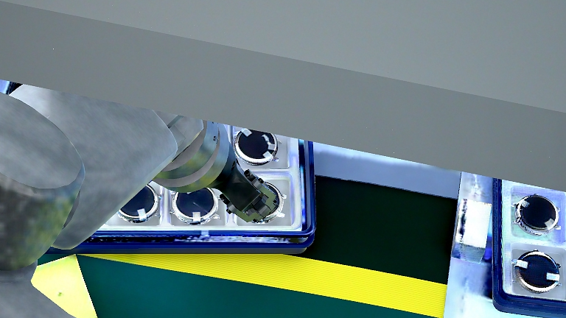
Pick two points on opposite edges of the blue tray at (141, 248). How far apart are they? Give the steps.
True size: about 26.3 cm
Edges: (47, 253), (312, 243)
Apparent size = sqrt((312 - 47)^2 + (253 - 243)^2) = 265 px
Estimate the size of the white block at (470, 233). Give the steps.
True size: about 6.3 cm
Edges: (466, 261), (476, 201)
Apparent size = sqrt((476 - 466)^2 + (261 - 201)^2) = 61 px
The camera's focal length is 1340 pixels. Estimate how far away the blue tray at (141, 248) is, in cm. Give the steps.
Distance from the camera = focal length * true size / apparent size = 1340 * 26.3 / 265 = 133.0 cm
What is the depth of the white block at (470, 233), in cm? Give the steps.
Distance from the camera = focal length * true size / apparent size = 1340 * 6.3 / 61 = 138.4 cm
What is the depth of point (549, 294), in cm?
133.9
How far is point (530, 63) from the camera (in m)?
0.554
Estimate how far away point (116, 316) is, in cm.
130.3
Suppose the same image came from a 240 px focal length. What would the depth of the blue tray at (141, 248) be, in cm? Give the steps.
Distance from the camera = focal length * true size / apparent size = 240 * 26.3 / 265 = 23.8 cm
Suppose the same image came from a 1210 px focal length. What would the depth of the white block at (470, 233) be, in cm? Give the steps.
Distance from the camera = focal length * true size / apparent size = 1210 * 6.3 / 61 = 125.0 cm
